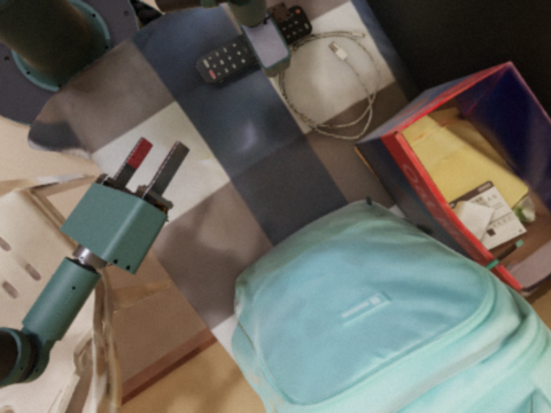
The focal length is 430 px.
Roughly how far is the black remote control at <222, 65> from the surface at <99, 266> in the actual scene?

About 0.40 metres apart.

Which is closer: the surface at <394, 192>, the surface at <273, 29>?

That would be the surface at <273, 29>.

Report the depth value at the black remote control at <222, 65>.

Around 0.73 metres.

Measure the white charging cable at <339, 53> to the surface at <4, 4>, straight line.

Around 0.59 metres, point to point.

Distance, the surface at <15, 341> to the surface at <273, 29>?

That's roughly 0.48 metres.

